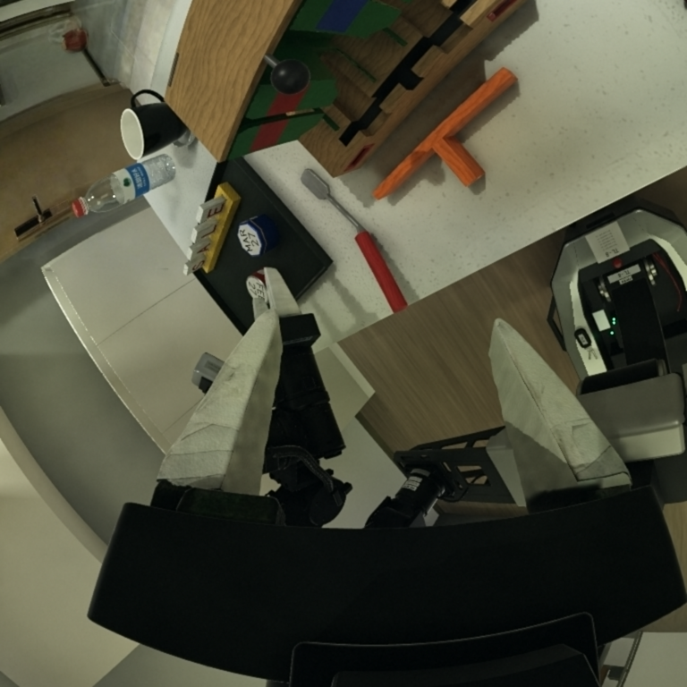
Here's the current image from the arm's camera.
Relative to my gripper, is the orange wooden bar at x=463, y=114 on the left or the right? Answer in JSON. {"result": "right"}
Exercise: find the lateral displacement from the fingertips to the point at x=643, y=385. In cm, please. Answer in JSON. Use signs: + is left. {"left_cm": -33}
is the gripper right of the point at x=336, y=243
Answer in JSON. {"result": true}
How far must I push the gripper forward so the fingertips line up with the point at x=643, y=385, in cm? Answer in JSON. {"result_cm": 11}
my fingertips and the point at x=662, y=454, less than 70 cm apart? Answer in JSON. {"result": true}
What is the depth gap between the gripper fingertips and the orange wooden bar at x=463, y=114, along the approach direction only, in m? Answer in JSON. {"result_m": 0.19}
